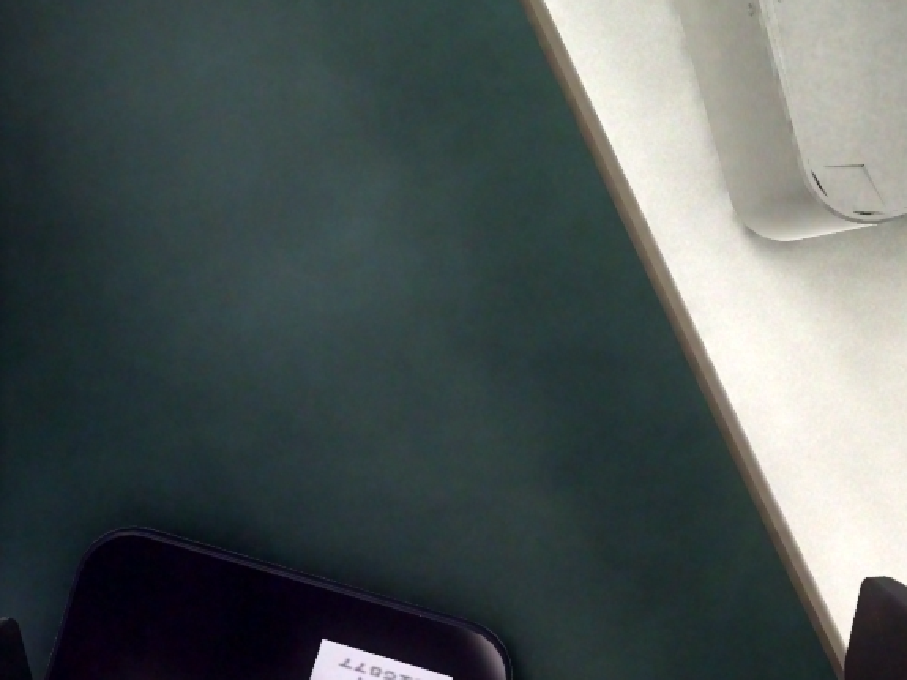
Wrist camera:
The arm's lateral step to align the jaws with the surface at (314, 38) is 0.9 inches left.
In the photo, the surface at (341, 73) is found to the left of the gripper.
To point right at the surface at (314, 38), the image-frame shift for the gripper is up.
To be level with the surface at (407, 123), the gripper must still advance 3.7 inches.
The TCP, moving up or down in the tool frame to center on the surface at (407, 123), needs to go 1.2 inches up.
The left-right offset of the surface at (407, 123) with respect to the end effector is 0.3 inches left.
